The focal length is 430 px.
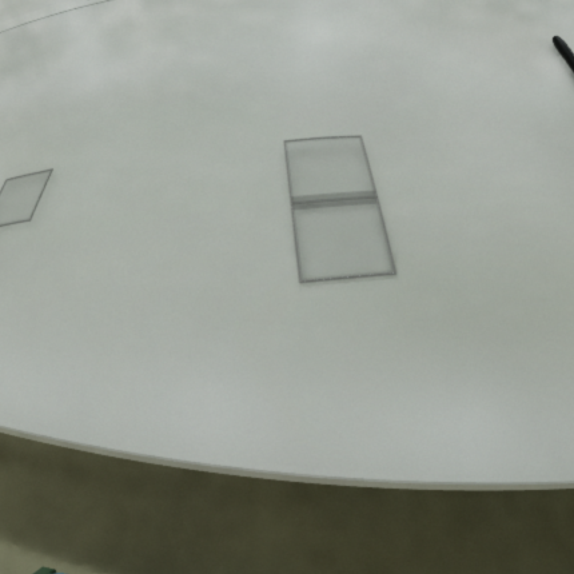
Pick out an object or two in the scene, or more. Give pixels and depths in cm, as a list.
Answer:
- clear plastic panel (337, 199): 24.2 cm

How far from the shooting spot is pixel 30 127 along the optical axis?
33.5 centimetres

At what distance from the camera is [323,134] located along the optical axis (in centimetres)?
28.6

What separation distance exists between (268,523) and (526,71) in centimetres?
88.5

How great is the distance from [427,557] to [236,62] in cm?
91.2

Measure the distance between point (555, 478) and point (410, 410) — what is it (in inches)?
3.11

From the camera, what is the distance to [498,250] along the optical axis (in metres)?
0.227

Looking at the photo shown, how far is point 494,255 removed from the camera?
22.5 centimetres

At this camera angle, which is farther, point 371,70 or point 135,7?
point 135,7

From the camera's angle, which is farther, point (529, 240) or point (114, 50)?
point (114, 50)

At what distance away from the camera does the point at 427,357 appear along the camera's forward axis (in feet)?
0.640

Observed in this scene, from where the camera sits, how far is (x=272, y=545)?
30.67 inches

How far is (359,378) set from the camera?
0.192m

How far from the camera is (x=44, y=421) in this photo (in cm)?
18.9

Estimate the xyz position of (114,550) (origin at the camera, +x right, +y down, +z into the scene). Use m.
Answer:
(-0.397, 0.566, 0.781)

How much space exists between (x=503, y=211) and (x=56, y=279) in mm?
273

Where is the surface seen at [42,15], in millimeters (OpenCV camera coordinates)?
(-397, -451, 535)

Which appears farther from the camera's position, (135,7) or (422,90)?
(135,7)
